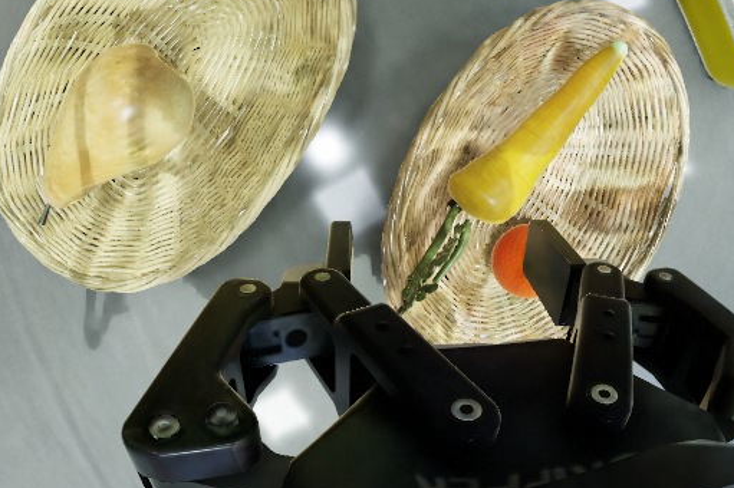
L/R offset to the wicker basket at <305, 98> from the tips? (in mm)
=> Close to 56 millimeters to the left.
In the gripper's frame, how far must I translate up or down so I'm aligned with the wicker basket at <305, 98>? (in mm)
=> The gripper should go 38 millimeters up.
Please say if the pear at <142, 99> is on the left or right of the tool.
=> It's left for the pear at <142, 99>.
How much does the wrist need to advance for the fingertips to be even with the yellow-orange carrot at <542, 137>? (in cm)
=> Approx. 8.6 centimeters.
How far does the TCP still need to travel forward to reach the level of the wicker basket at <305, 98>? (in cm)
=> 7.8 centimeters forward.
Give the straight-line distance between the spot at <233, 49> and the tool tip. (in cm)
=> Approximately 16.5 centimeters.
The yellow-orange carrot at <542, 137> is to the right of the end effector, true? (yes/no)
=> yes
